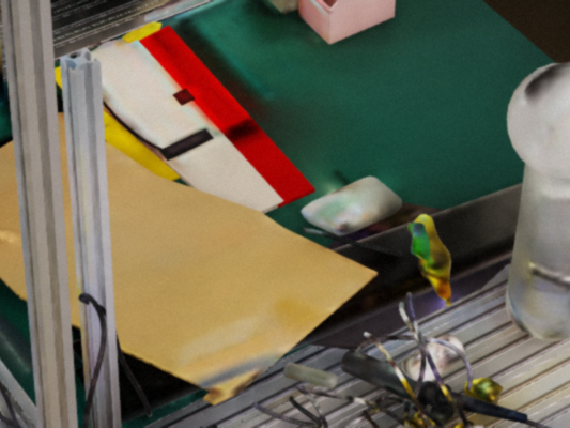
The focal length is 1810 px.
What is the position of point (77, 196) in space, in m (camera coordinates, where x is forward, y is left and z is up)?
(1.883, 0.215, 0.018)

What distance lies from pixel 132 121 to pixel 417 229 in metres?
0.513

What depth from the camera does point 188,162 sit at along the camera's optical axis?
2540 millimetres

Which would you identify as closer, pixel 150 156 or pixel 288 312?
pixel 288 312

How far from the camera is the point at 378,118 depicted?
2.625m

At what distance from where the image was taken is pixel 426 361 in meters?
2.217

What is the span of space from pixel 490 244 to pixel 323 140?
0.330m

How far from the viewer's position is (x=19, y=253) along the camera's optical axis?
236.4cm

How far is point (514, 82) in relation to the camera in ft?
8.821

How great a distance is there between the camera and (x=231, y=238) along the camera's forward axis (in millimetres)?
2389

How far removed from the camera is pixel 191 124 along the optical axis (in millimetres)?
2596

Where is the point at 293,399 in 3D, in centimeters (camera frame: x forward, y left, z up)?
(220.9, -1.0, -22.6)

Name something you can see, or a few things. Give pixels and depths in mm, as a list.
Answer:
- cardboard sheet (225, 308): 2277 mm
- whitish rounded block (353, 204): 2443 mm

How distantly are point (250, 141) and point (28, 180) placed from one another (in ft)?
3.424

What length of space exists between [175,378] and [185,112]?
54.8cm

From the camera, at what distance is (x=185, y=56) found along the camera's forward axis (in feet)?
8.878

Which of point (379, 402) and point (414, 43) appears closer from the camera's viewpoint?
point (379, 402)

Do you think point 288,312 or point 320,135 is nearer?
point 288,312
